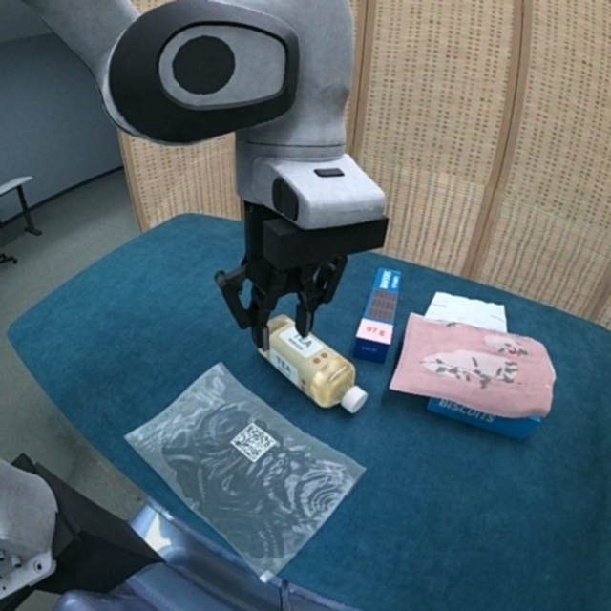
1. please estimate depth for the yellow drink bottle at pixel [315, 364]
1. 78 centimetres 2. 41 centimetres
2
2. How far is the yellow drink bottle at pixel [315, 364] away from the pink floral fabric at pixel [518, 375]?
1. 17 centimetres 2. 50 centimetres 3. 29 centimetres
3
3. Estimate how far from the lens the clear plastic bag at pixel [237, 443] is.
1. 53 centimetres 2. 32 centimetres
2
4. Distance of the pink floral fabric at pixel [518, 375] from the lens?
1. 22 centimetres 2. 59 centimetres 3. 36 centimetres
3
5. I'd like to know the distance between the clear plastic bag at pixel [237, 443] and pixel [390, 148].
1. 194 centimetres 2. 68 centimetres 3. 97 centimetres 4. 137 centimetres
3
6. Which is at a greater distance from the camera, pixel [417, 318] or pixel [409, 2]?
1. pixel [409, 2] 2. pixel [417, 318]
1
